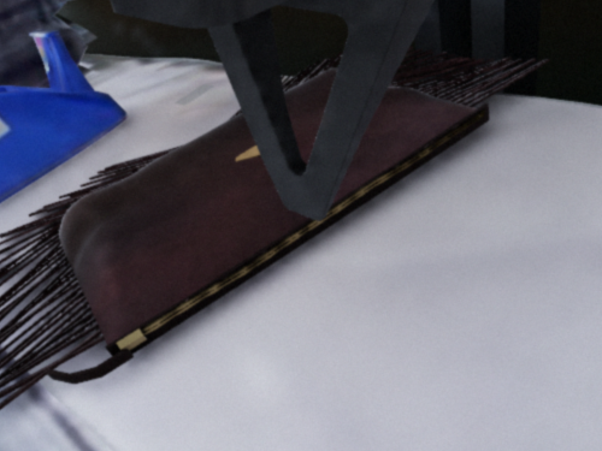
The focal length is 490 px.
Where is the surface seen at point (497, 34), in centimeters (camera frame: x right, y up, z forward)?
(23.3, 22.2, 57.1)

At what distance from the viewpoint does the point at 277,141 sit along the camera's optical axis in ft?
0.46

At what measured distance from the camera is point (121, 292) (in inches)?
10.51

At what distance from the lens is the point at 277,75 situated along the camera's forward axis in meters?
0.14

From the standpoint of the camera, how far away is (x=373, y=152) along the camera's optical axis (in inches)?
12.06

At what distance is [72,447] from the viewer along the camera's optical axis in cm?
21.9

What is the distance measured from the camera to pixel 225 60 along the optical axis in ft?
0.45

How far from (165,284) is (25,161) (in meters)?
0.25

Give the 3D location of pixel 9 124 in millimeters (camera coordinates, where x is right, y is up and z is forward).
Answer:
(-234, 80, 427)

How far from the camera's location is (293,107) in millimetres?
361

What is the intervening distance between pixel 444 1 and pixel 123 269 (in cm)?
53.8

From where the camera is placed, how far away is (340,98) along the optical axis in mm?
119

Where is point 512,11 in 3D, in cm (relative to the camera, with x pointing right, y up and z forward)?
(24.5, 24.3, 55.8)

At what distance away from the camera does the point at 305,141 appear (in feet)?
1.07

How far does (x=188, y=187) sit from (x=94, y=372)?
0.12m
